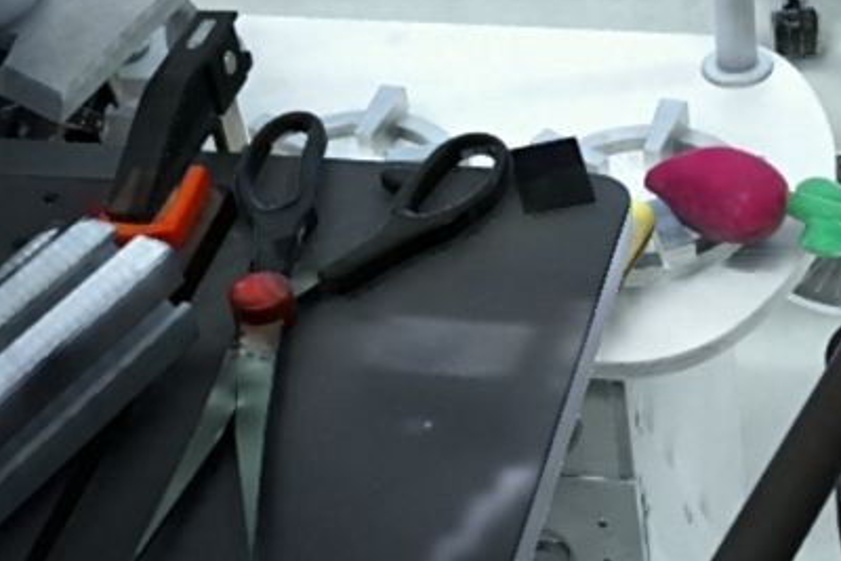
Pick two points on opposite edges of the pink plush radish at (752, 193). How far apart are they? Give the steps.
Real size: about 4.7 cm
Edges: (746, 243), (758, 155)
Size in pixels = sqrt((758 - 746)^2 + (243 - 155)^2) = 89 px
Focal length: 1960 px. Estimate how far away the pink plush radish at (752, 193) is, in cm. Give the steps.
Distance = focal length * real size / size in pixels = 1960 * 4.7 / 89 = 103.5 cm
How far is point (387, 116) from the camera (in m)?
1.142
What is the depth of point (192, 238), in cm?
66.4
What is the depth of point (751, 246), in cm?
105.7
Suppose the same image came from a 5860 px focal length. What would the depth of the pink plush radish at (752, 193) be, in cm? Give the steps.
Distance = focal length * real size / size in pixels = 5860 * 4.7 / 89 = 309.5 cm
